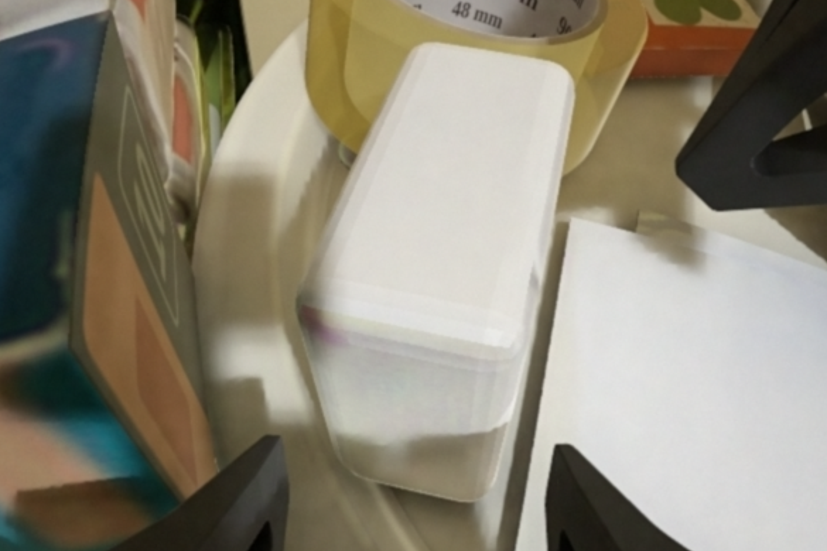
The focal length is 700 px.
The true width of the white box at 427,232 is 3.7 centimeters.
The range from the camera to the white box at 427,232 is 11.3 centimeters.
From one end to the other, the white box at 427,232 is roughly 9.7 centimeters.
